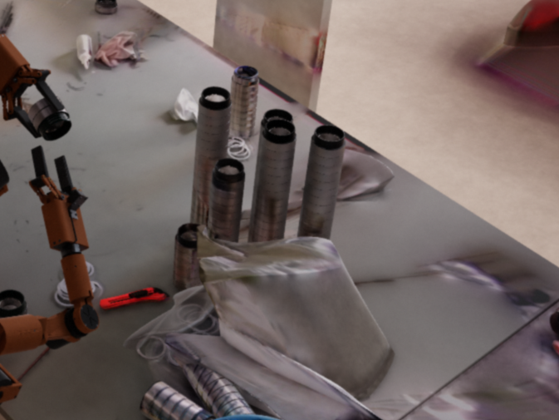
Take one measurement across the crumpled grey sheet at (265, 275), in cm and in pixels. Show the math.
Real span ≈ 44.0 cm
Edges: (197, 236), (391, 348)
Apparent span = √((391 − 197)² + (348 − 236)²) = 224 px
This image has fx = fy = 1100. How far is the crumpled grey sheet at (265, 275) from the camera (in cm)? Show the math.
Depth = focal length × real span ÷ apparent span = 1100 × 44.0 ÷ 224 = 216.1 cm
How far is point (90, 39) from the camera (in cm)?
312.0
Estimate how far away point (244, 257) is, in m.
2.110
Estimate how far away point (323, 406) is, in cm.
199.7
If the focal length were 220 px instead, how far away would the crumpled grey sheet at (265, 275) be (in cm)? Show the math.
Depth = focal length × real span ÷ apparent span = 220 × 44.0 ÷ 224 = 43.2 cm
